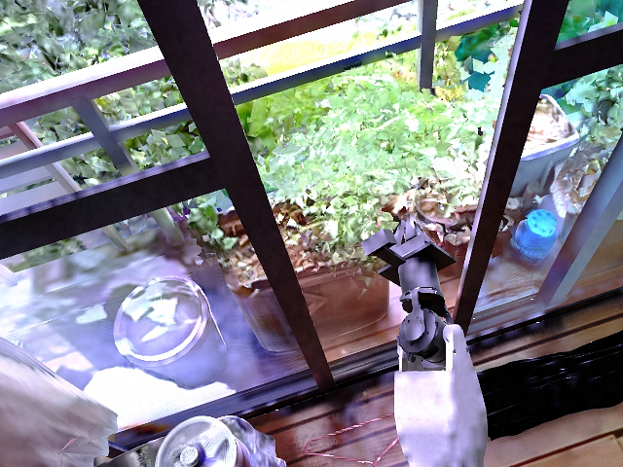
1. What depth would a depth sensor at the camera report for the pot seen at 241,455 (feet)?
around 3.8 ft
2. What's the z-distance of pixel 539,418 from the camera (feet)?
around 4.8 ft
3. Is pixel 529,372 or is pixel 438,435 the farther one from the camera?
pixel 529,372
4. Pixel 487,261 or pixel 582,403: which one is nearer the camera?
pixel 487,261
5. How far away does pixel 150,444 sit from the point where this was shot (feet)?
around 4.3 ft
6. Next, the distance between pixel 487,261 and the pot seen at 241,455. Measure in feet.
around 2.4 ft
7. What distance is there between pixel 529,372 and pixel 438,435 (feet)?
around 3.4 ft
